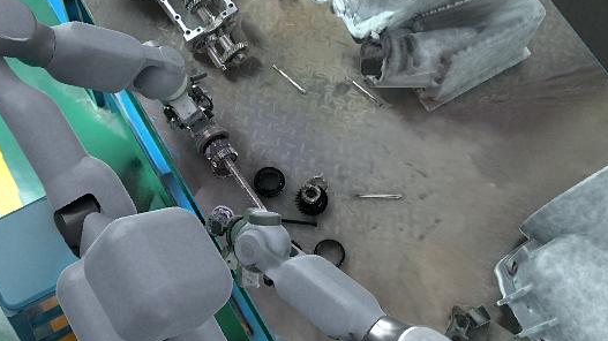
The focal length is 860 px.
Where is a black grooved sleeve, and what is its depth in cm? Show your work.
Location: (259, 186)
Edges: (254, 182), (284, 182)
Size in the image = 284 - 254 = 30 px
Actual size ≈ 6.6 cm
Depth = focal length * actual size / size in the image = 860 * 6.6 / 30 = 189.2 cm
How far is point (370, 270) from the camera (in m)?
1.816
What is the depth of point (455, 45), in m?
1.776
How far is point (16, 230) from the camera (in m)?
2.119
